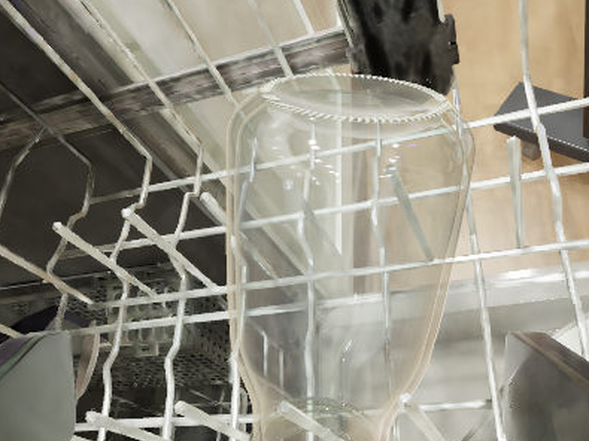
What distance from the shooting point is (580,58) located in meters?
1.035

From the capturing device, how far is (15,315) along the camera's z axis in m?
0.727

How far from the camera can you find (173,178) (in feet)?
1.627

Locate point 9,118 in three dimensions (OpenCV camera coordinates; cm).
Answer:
(-20.2, -7.2, 42.1)

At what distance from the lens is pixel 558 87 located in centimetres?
102.4

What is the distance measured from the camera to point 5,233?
591mm

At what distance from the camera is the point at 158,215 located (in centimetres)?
55.3

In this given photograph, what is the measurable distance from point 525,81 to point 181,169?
0.267 meters

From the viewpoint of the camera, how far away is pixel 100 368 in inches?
26.48

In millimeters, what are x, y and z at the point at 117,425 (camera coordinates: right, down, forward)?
(-73, 85, 240)

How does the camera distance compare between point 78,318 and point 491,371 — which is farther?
point 78,318

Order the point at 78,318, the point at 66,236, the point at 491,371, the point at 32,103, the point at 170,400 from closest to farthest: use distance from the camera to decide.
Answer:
the point at 491,371 → the point at 66,236 → the point at 170,400 → the point at 32,103 → the point at 78,318

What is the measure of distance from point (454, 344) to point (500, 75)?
0.594 meters

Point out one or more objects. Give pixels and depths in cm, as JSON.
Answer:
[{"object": "clear glass container", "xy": [315, 355], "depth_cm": 17.7}]

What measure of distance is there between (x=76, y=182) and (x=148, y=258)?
143mm

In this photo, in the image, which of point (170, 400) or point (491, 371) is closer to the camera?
point (491, 371)

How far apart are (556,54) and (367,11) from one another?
2.896ft

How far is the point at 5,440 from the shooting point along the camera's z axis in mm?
87
